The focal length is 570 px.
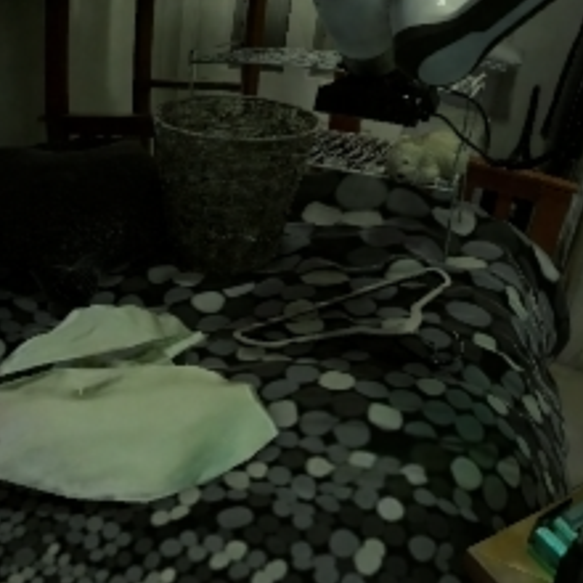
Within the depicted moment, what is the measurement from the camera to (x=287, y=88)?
89.12 inches

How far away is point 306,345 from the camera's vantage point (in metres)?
0.790

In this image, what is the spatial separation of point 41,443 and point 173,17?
2.234m

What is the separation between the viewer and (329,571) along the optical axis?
461mm

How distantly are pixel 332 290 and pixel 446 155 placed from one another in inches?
14.16

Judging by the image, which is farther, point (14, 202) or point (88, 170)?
point (88, 170)

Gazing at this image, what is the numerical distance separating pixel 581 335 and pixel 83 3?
2346mm

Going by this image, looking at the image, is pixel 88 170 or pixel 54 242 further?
pixel 88 170

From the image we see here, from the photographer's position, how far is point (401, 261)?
1.023 m

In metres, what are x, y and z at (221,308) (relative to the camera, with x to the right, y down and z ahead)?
(-0.112, 0.025, 0.912)

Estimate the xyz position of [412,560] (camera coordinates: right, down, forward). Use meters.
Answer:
(0.111, 0.252, 0.483)

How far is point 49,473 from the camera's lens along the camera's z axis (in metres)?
0.511

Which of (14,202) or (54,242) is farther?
(14,202)

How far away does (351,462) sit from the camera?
0.581m

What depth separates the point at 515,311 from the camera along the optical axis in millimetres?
1010

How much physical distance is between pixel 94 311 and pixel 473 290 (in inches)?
25.72

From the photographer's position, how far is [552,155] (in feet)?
1.901
